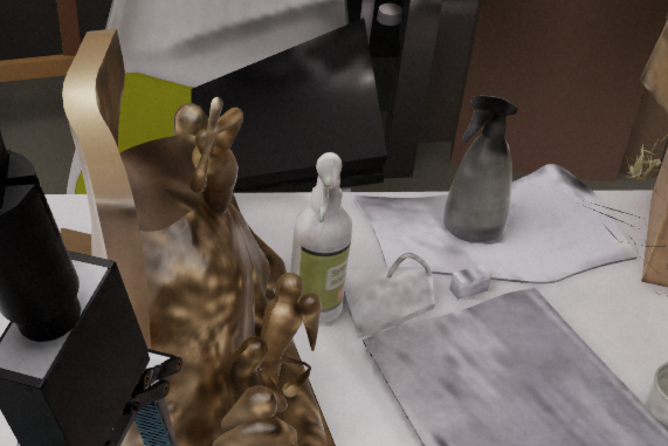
Q: Let me know whether the grey spray bottle at pixel (483, 173) exceeds 0.04 m in width. (yes/no)
A: Yes.
Q: depth from camera for the grey spray bottle at pixel (483, 173)
[m] No need to be exact. Just the number.
A: 1.6
